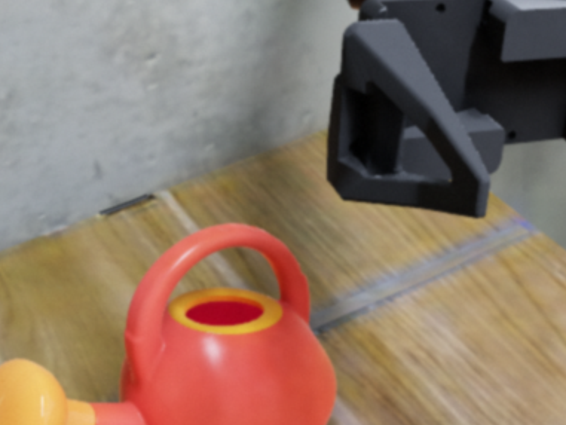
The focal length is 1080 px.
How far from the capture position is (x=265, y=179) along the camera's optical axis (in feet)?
2.99

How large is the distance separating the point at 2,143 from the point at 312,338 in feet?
1.02

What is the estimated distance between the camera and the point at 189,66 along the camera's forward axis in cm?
87.8

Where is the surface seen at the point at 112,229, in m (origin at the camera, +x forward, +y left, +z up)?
(0.881, 0.136, -0.014)

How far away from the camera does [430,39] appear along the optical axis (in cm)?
41.3

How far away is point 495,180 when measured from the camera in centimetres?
109.7

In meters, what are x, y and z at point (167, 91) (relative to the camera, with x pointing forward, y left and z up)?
(0.879, 0.092, 0.097)

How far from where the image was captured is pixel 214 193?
2.965 ft

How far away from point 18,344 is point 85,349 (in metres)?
0.05

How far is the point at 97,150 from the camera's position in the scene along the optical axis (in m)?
0.88

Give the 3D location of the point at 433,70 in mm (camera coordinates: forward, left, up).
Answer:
(420, -59, 55)

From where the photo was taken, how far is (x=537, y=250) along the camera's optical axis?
789mm

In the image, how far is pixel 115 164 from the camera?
0.89m

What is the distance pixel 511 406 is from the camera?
667 millimetres

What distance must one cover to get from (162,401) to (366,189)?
0.27 metres
